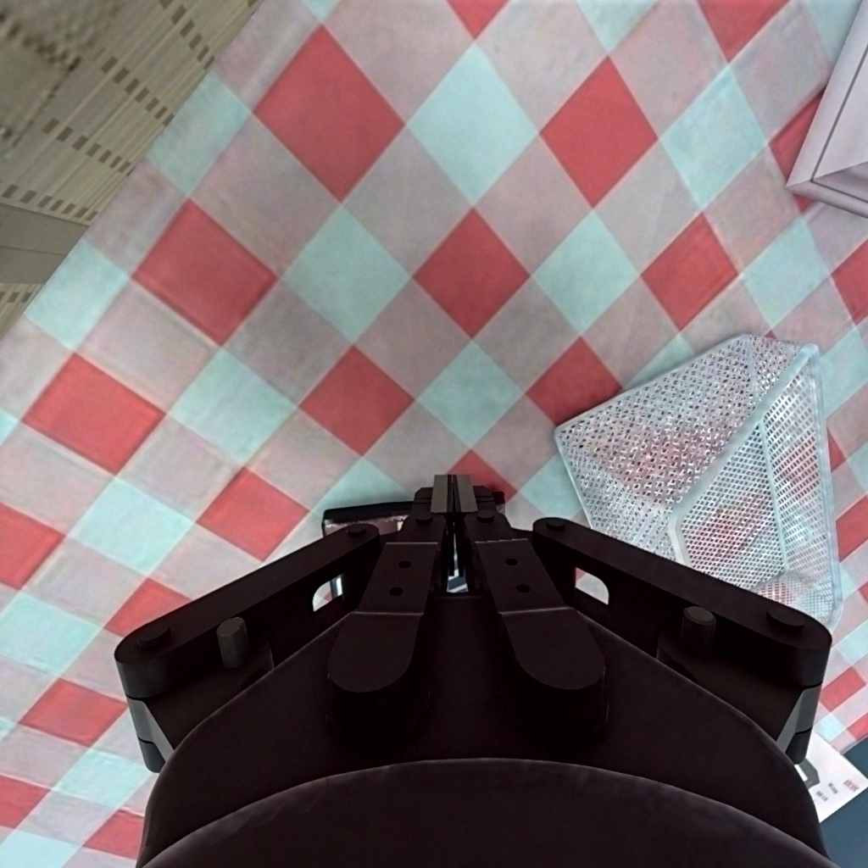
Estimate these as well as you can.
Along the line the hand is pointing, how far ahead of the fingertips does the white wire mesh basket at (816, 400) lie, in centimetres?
6.2 cm

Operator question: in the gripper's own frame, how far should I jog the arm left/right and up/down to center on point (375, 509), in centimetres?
Left by 3.9 cm / down by 2.6 cm

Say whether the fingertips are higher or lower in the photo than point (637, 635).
Higher

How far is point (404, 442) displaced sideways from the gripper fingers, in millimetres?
Left by 24 mm

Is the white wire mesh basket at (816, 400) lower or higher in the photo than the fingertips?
Higher

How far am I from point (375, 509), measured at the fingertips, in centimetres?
7.1 cm

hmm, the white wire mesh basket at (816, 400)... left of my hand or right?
Right

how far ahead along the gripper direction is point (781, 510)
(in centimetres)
11.5 cm

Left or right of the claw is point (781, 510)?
Right

